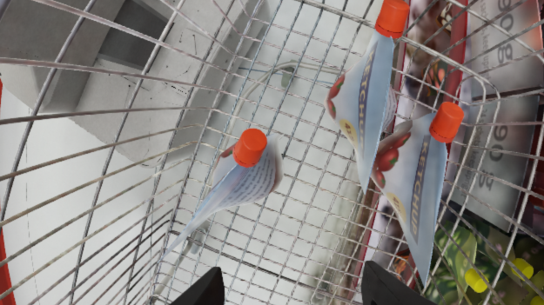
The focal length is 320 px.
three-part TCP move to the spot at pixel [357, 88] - Right by 5.3 centimetres, up by 4.5 centimetres, forward by 15.5 centimetres
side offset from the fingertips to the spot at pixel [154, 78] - Left by 10.4 centimetres
